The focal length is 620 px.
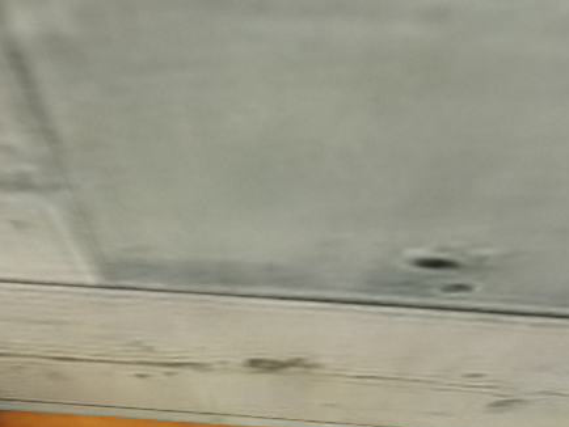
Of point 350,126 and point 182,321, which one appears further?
point 182,321

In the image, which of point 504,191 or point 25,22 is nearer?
point 25,22

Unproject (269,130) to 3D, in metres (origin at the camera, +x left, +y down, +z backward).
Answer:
(0.002, -0.012, -0.094)

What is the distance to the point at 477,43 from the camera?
78mm

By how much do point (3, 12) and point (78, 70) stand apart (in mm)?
12

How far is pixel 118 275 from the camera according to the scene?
13.7 centimetres

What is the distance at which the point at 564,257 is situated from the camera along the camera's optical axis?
0.392 ft

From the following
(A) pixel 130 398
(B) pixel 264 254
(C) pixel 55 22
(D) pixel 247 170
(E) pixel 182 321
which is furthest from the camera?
(A) pixel 130 398

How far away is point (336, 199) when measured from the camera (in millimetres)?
108

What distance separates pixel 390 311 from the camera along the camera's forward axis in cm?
14.4

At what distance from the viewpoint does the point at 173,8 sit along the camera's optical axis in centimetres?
7.6

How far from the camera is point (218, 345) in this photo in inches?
6.67

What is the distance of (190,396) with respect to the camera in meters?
0.21

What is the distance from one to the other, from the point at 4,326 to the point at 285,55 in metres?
0.13

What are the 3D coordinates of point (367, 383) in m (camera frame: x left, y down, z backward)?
(-0.025, 0.052, -0.189)

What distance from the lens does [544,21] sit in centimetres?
7.5

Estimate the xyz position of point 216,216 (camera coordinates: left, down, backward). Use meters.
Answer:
(0.012, 0.001, -0.115)

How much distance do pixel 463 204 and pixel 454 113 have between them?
0.02 metres

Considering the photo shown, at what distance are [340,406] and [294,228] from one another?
0.380 ft

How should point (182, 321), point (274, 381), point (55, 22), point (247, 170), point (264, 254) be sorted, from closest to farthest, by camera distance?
1. point (55, 22)
2. point (247, 170)
3. point (264, 254)
4. point (182, 321)
5. point (274, 381)

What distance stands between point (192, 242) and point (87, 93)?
0.04 metres

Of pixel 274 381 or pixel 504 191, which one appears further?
pixel 274 381
